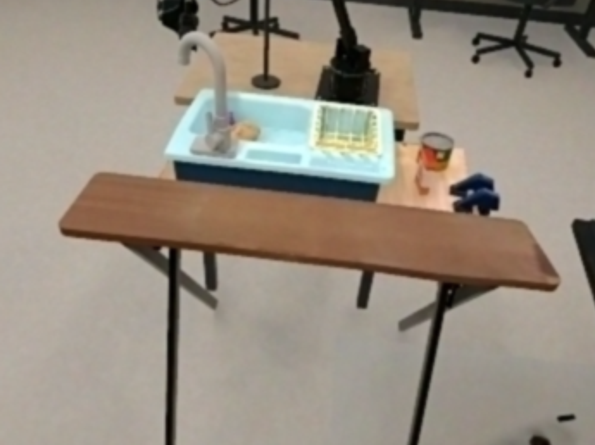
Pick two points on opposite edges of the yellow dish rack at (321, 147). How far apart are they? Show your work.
Real span ≈ 12.6 cm
Edge pixels: (312, 126), (380, 133)
Span in pixels = √((380 − 312)² + (133 − 126)²) = 68 px
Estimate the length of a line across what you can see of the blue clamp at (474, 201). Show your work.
Real span ≈ 8.1 cm
Edge pixels: (453, 201), (500, 201)
Span in pixels = 500 − 453 = 47 px
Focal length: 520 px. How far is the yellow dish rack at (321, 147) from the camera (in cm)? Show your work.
Depth = focal length × real span / span in pixels = 520 × 12.6 / 68 = 96.4 cm
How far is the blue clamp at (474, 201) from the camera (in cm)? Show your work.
Depth = focal length × real span / span in pixels = 520 × 8.1 / 47 = 89.6 cm
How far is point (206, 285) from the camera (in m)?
1.763
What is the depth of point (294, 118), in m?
1.038
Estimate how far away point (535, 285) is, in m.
0.667
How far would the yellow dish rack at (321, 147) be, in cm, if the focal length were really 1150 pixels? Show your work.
Depth = focal length × real span / span in pixels = 1150 × 12.6 / 68 = 213.1 cm
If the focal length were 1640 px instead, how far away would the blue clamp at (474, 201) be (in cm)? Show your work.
Depth = focal length × real span / span in pixels = 1640 × 8.1 / 47 = 282.6 cm
